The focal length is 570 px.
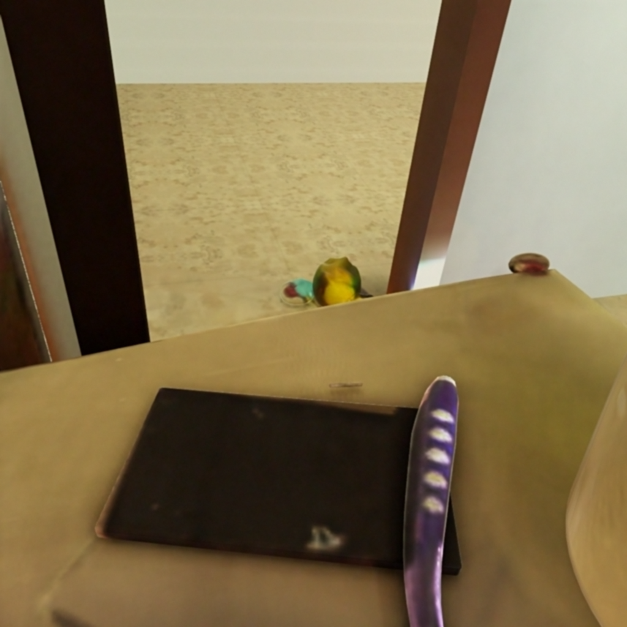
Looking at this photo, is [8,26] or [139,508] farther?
[8,26]

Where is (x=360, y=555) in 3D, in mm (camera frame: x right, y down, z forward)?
(16, 82, 192)

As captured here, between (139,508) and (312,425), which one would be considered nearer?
(139,508)

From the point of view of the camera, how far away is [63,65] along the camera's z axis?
0.242m

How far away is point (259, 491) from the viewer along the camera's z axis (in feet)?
0.684

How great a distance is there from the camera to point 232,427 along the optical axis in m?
0.231

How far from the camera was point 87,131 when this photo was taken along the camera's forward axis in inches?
10.31

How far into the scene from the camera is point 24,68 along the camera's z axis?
0.771ft

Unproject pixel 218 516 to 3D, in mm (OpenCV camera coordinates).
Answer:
(-33, 71, 199)

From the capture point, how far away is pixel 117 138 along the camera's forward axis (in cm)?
27.0

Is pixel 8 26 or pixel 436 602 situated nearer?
pixel 436 602

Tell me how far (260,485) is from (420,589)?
6.7cm

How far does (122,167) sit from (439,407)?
18.8 centimetres

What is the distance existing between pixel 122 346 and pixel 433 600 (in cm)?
23.6

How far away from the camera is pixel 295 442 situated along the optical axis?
0.746ft

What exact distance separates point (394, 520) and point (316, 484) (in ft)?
0.101

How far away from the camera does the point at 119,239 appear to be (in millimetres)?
301
